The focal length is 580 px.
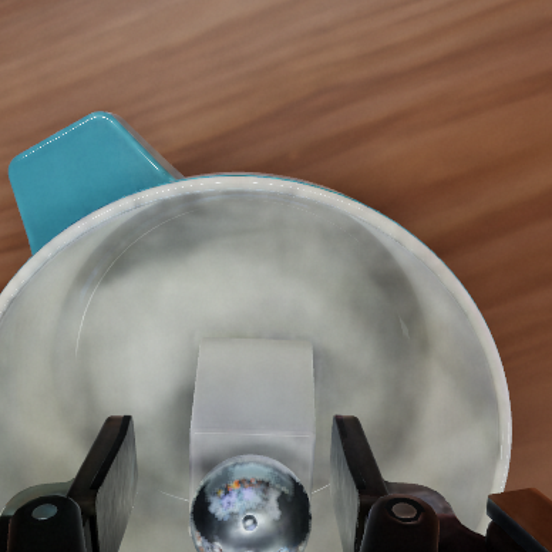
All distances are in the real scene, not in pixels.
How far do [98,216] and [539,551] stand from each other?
9.8 centimetres

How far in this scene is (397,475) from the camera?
18.1cm

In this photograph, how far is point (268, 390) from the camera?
0.491ft

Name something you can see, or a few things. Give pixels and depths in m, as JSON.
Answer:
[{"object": "salt cellar", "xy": [265, 470], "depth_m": 0.119}]

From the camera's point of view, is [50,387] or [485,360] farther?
[50,387]

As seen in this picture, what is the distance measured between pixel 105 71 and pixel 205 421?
0.350 ft

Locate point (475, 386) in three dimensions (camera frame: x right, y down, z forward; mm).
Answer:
(48, 27, 142)

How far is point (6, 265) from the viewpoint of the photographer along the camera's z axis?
0.596ft

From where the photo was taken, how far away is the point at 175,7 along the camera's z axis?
0.17 m

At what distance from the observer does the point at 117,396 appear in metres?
0.19

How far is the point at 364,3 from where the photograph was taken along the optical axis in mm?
168

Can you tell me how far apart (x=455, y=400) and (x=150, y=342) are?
3.68 inches

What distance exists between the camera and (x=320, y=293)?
0.18m

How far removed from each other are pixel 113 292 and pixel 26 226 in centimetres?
5.9

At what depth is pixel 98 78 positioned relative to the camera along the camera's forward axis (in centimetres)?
17.1

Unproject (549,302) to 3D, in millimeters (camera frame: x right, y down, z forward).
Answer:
(88, 8, 189)

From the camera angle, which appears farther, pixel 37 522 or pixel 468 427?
pixel 468 427

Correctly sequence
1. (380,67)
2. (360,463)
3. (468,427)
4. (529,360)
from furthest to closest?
(529,360) → (380,67) → (468,427) → (360,463)
